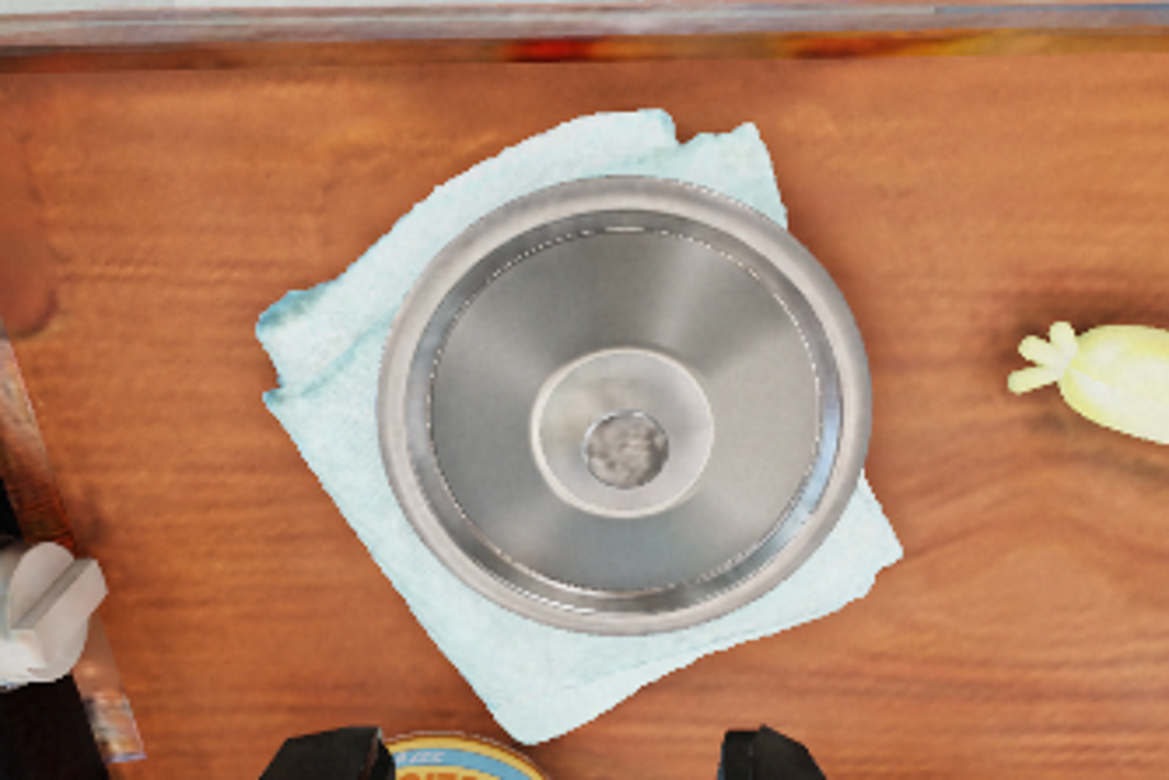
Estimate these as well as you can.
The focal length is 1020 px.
Check whether the width of the silver pot lid is under 3 inches.
Answer:
Nope
Estimate the camera's range to the silver pot lid. I need it in inches.
Answer:
8.1
Which object lies further away from the lens, the light teal cloth or the stove knob at pixel <40, 617>?
Answer:
light teal cloth
